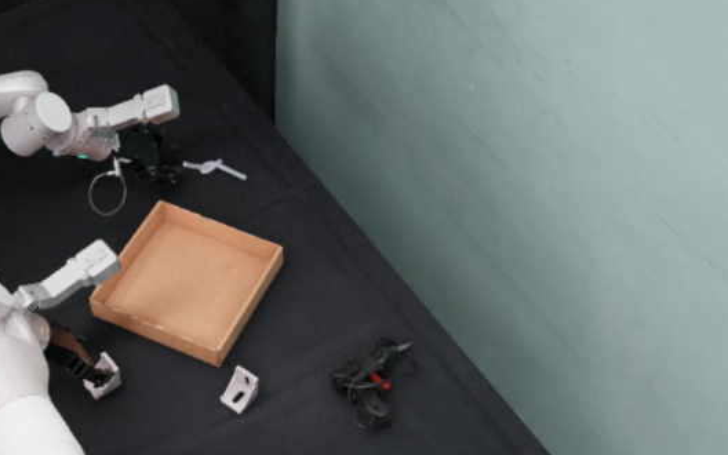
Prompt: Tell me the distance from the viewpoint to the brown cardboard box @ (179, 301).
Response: about 1.84 m

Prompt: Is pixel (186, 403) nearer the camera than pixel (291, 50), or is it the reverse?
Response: pixel (186, 403)

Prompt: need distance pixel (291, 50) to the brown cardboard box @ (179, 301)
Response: about 0.90 m

